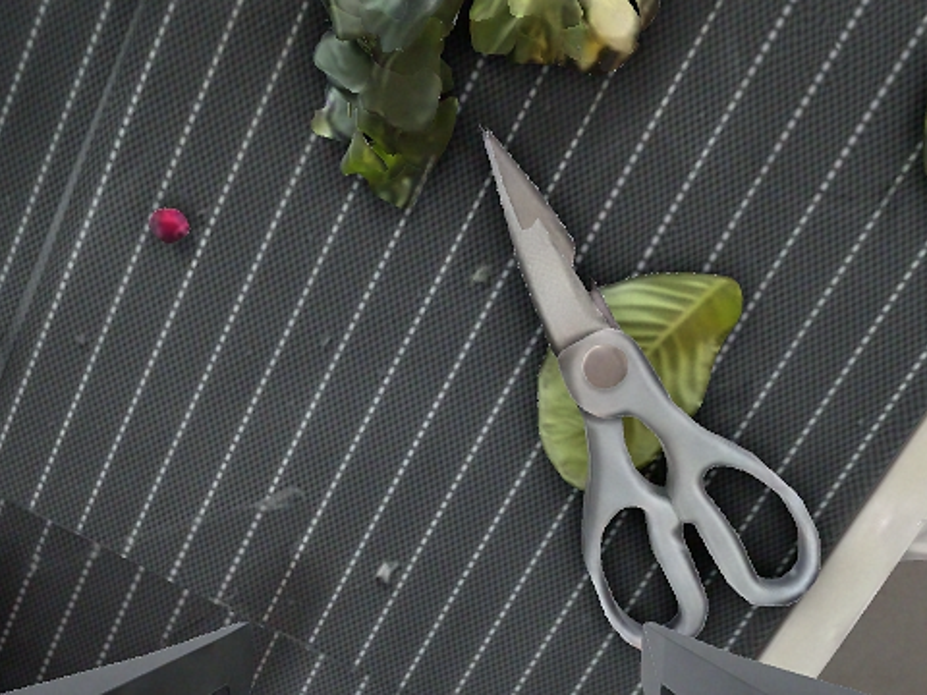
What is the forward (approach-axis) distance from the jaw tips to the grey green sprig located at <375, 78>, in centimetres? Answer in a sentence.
Along the gripper's pointing direction, the grey green sprig located at <375, 78> lies ahead of the fingertips by 7.7 cm.
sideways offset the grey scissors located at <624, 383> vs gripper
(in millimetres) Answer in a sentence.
The horizontal offset in the image from the tool tip to the grey scissors located at <624, 383> is 56 mm to the right.
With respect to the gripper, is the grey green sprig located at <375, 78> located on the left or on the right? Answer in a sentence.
The grey green sprig located at <375, 78> is positioned to the gripper's left.
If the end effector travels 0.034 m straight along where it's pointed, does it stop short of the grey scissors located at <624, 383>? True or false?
true
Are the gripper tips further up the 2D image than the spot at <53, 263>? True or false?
False.
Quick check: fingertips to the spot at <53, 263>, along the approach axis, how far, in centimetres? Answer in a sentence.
In the pointing direction, the distance still to close between the jaws and the spot at <53, 263> is 10.2 cm.
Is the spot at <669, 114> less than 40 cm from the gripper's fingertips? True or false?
true
